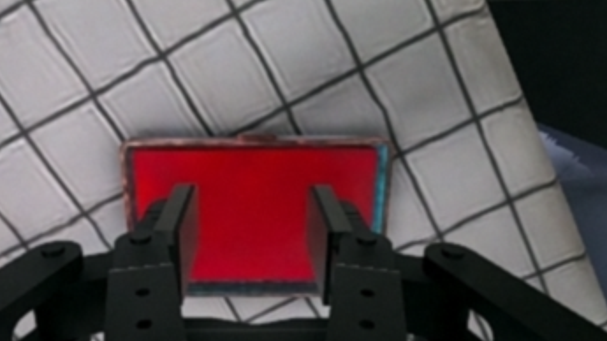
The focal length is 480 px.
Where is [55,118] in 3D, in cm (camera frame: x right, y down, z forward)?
(-11.8, -2.5, 21.4)

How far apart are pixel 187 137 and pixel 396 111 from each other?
0.327ft

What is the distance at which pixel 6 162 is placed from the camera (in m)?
0.22

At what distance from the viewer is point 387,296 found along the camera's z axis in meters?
0.09

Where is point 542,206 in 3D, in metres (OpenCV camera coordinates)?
(0.119, 0.018, 0.254)

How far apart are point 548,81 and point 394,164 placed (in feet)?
1.03

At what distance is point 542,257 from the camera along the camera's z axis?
0.865 ft

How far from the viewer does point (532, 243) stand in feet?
0.85

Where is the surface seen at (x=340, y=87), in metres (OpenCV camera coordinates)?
(0.016, -0.039, 0.223)

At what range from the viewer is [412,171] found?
0.792ft

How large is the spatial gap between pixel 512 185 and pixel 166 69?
0.18 m

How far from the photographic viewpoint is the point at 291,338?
81mm

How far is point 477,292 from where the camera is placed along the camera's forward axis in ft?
0.32

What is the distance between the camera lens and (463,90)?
22.9 cm

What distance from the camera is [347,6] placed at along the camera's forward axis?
0.21m
